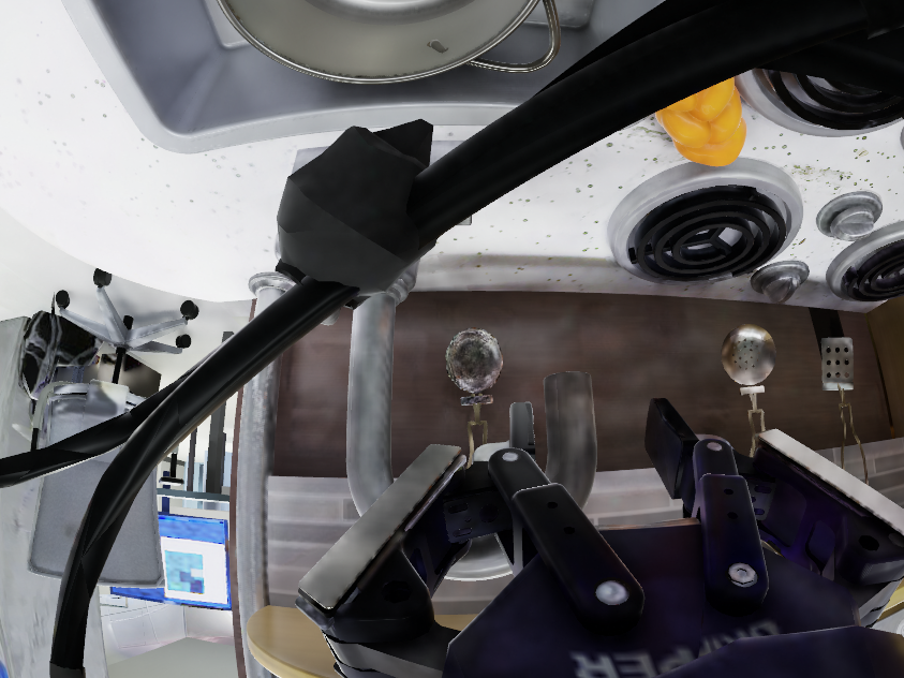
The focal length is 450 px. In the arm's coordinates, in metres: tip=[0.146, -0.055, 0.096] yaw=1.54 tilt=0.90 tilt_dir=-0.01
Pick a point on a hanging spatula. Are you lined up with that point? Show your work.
Hanging spatula: pixel (833, 356)
Going straight down, the gripper lands at: (584, 373)
Offset right in the image ≈ 0.230 m
Offset up in the image ≈ -0.112 m (measured parallel to the ground, though from here the point appears above the landing spot)
Image right, in the arm's axes = (cos(yaw), sin(yaw)) = (cos(1.54), sin(1.54)) = (0.031, 1.000)
Image up, in the arm's axes = (-sin(yaw), cos(yaw)) = (-1.000, 0.031)
Move = offset right * image right + offset up * image up = 0.230 * (0.031, 1.000) + (-0.112) * (-1.000, 0.031) = (0.119, 0.227) m
New position = tip + move = (0.146, -0.055) + (0.119, 0.227) = (0.265, 0.172) m
Length of the move = sqrt(0.119^2 + 0.227^2) = 0.256 m
Lined up (within 0.02 m)? 0.256 >= 0.02, so no
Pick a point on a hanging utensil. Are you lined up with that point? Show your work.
Hanging utensil: pixel (470, 350)
Going straight down, the gripper lands at: (584, 373)
Offset right in the image ≈ -0.053 m
Offset up in the image ≈ -0.097 m (measured parallel to the ground, though from here the point appears above the landing spot)
Image right, in the arm's axes = (cos(yaw), sin(yaw)) = (cos(1.54), sin(1.54)) = (0.031, 1.000)
Image up, in the arm's axes = (-sin(yaw), cos(yaw)) = (-1.000, 0.031)
Move = offset right * image right + offset up * image up = -0.053 * (0.031, 1.000) + (-0.097) * (-1.000, 0.031) = (0.095, -0.056) m
New position = tip + move = (0.146, -0.055) + (0.095, -0.056) = (0.241, -0.111) m
Length of the move = sqrt(0.095^2 + (-0.056)^2) = 0.110 m
Lined up (within 0.02 m)? 0.110 >= 0.02, so no
